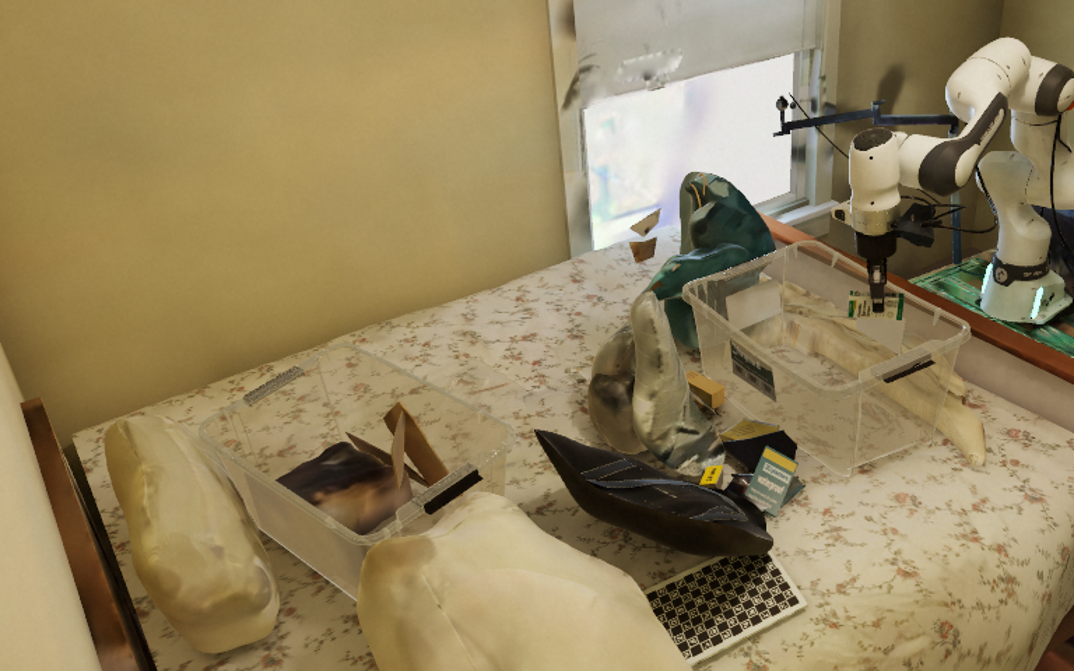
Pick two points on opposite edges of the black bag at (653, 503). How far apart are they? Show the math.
Actual size ~ 42.3 cm
Edges: (555, 469), (773, 545)
Size in pixels = sqrt((773 - 555)**2 + (545 - 469)**2) = 231 px
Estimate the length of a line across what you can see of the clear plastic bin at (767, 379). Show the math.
Actual size ~ 62.7 cm
Edges: (689, 282), (939, 418)
Size in pixels = sqrt((939 - 689)**2 + (418 - 282)**2) = 285 px
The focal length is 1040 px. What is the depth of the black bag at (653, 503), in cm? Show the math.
Distance = focal length * actual size / size in pixels = 1040 * 42.3 / 231 = 190.4 cm
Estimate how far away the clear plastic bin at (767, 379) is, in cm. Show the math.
Distance = focal length * actual size / size in pixels = 1040 * 62.7 / 285 = 228.8 cm
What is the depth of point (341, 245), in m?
2.920
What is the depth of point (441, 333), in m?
2.840
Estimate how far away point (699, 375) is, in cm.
249.2
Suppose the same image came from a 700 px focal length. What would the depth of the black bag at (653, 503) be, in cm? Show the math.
Distance = focal length * actual size / size in pixels = 700 * 42.3 / 231 = 128.2 cm
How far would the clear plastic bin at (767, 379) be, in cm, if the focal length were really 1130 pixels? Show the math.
Distance = focal length * actual size / size in pixels = 1130 * 62.7 / 285 = 248.6 cm
